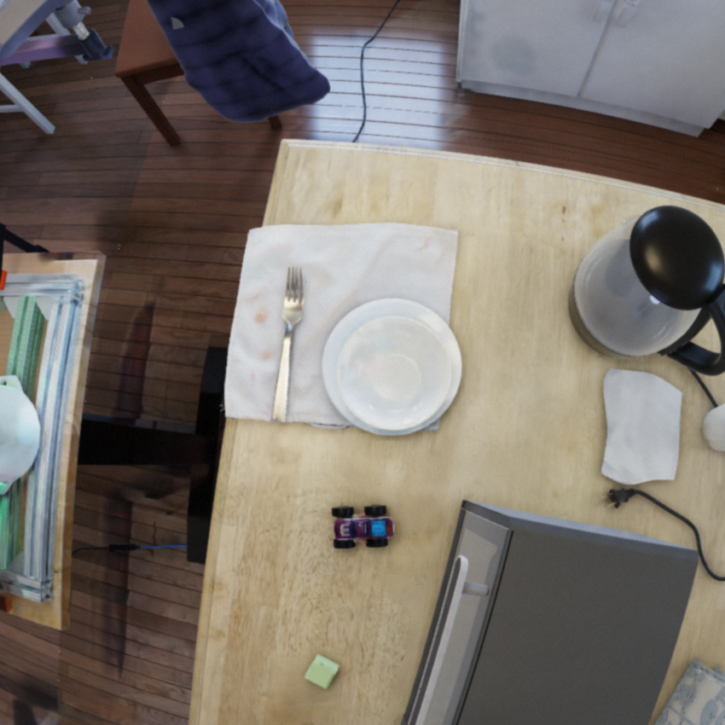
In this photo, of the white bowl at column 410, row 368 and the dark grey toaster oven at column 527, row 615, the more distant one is the white bowl.
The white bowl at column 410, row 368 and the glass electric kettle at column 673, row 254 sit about 346 mm from each other.
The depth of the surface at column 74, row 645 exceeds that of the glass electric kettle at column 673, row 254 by 1057 mm.
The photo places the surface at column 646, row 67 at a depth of 1410 mm.
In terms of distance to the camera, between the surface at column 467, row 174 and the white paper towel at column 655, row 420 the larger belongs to the surface at column 467, row 174.
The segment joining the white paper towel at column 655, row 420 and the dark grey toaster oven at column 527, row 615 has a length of 340 mm.
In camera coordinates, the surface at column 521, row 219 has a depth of 732 mm.
